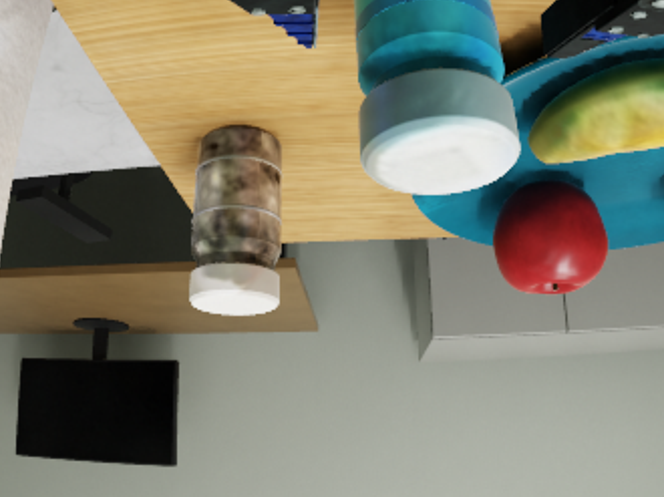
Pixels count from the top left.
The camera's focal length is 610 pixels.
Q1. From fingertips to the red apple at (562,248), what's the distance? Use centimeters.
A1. about 18.7 centimeters

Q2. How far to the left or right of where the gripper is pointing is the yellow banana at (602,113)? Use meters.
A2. 0.082 meters right

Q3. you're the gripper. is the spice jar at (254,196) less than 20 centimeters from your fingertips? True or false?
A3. true

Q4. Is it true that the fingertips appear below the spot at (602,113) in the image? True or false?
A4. false

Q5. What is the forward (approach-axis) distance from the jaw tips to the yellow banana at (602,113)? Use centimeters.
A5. about 5.1 centimeters

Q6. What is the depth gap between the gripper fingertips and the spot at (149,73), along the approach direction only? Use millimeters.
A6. about 84 millimeters

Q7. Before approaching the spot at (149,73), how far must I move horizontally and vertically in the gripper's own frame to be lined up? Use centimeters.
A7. 10.4 centimeters left, 1.2 centimeters up

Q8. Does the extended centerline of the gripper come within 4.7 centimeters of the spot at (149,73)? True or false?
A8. false

